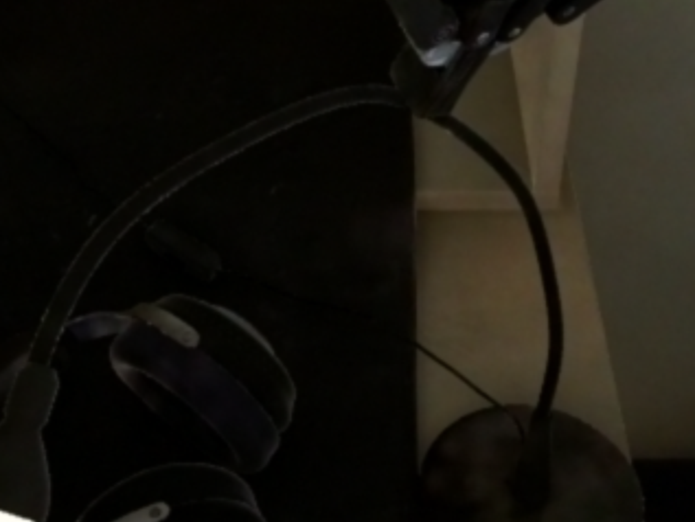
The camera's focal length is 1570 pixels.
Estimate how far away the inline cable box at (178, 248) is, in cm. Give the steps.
Real size ≈ 5.0 cm
Opposite edges: (148, 230), (214, 271)
Size in pixels = √((214 - 148)² + (271 - 230)²) = 78 px
Distance = focal length × real size / size in pixels = 1570 × 5.0 / 78 = 100.6 cm
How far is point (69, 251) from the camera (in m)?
1.01
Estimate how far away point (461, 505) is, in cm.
84.5
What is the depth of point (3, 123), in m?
1.09
